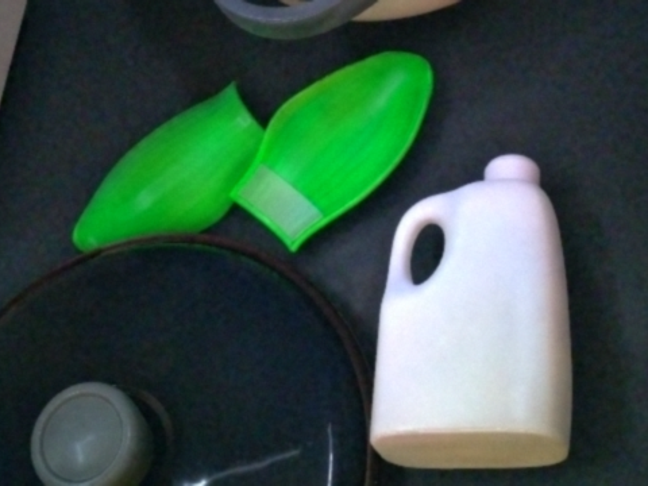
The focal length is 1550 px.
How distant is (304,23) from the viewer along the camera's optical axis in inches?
13.55

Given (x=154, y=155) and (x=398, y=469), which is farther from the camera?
(x=154, y=155)

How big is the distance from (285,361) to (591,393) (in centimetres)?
6.8

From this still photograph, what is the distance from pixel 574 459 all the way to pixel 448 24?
116 mm

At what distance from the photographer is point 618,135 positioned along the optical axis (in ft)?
1.180

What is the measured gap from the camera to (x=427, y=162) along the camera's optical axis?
14.70 inches

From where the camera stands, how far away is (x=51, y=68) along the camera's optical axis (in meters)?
0.423

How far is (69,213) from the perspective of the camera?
40.2cm

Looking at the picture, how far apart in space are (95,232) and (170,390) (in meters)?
0.059

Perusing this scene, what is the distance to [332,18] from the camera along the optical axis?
344mm

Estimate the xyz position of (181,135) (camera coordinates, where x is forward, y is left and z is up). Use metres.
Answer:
(0.388, 0.036, 0.027)

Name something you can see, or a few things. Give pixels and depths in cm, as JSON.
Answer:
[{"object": "white toy jug", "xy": [471, 331], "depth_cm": 32.2}]

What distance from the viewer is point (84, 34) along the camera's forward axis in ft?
1.392

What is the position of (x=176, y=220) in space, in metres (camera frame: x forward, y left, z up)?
(0.384, 0.037, 0.006)

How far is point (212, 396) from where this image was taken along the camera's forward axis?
0.347 metres

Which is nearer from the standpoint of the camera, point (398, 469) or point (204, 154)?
point (398, 469)

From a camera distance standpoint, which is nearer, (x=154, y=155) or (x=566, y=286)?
(x=566, y=286)
